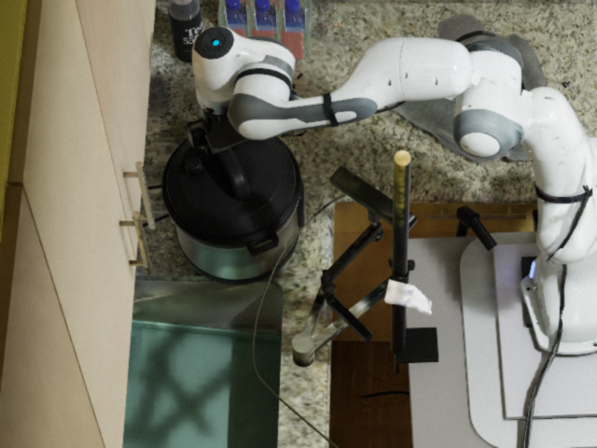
[INFO] the surface at column 50, row 200 observed depth: 2.6 m
[INFO] the surface at column 402, row 116 depth estimate: 4.2 m
[INFO] depth at the white strip at column 396, row 291: 3.7 m
[INFO] the surface at column 469, row 176 observed depth: 4.2 m
[INFO] the surface at column 559, row 103/the surface at column 483, row 182 closer to camera: the surface at column 559, row 103
[INFO] the surface at column 204, row 158 z-depth: 3.9 m
